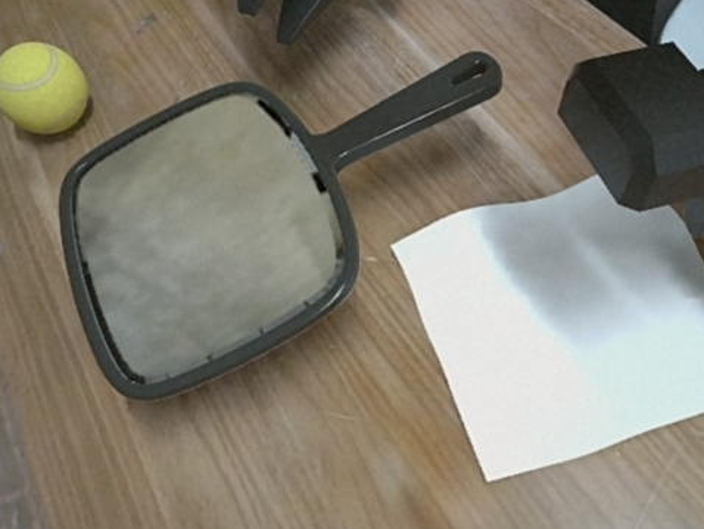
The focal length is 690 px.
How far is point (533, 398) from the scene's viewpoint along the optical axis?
1.109 feet

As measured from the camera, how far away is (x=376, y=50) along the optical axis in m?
0.50

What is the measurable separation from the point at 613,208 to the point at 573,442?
0.14 meters

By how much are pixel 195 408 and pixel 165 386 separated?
0.215 feet

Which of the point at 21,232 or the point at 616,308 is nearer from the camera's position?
the point at 616,308

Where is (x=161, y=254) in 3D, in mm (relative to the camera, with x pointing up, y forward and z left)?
(5, 371, 102)

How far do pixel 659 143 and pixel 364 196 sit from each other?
225 millimetres

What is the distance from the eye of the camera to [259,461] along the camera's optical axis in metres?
0.36

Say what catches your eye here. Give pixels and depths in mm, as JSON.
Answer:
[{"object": "yellow ball", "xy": [40, 87], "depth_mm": 494}, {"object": "black hand mirror", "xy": [178, 215], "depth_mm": 382}, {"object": "white paper", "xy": [619, 317], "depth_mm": 349}]

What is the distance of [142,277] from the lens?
36.6 cm

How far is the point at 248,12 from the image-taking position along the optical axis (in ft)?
1.32

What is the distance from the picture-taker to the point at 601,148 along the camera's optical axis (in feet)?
0.82

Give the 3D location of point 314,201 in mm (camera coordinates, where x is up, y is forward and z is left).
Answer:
(33, 363, 20)

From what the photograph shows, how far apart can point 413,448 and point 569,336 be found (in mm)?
99

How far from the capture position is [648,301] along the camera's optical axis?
350mm

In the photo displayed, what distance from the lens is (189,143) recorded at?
16.17 inches

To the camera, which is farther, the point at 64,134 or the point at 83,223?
the point at 64,134

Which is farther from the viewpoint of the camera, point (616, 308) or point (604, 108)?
point (616, 308)
